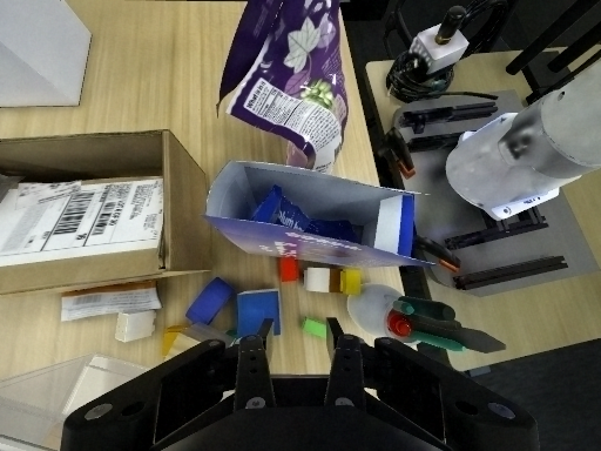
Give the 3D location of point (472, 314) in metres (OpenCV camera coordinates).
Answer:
(0.327, 0.169, 0.383)

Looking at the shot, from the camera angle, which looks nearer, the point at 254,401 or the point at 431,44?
the point at 254,401

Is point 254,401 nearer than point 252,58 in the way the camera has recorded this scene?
Yes

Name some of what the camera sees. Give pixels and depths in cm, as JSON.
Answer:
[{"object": "red cylinder", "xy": [399, 324], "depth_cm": 17.9}, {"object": "dark blue toy block", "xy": [210, 301], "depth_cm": 26.6}, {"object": "purple snack bag", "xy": [299, 68], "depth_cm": 24.7}, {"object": "red block", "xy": [287, 264], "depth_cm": 27.7}]

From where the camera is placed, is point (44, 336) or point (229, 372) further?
point (44, 336)

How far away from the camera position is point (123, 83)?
1.188 ft

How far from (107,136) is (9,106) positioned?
0.304m

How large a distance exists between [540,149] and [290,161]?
33.5 centimetres

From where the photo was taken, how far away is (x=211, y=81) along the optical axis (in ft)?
1.240

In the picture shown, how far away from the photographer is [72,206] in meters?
0.231

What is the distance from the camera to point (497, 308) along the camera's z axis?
1.272 ft

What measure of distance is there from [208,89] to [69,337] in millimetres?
435

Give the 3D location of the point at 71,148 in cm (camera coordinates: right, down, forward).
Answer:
(-26.5, -8.9, 23.2)

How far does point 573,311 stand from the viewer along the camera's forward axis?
39.5 cm

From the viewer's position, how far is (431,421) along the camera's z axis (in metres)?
0.079

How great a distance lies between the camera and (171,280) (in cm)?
29.1

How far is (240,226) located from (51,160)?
28.6cm

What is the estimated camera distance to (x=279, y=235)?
16.9cm
